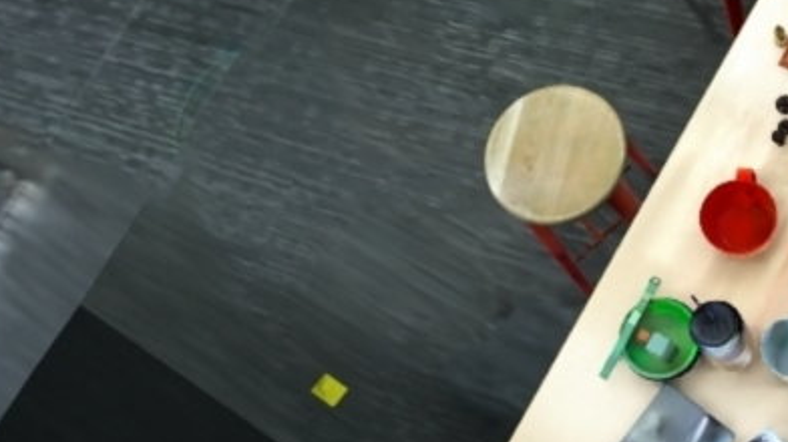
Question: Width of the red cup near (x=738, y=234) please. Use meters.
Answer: 0.14 m

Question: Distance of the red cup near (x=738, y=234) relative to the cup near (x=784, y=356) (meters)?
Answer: 0.24 m

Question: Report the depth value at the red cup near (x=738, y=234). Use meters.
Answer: 2.20 m

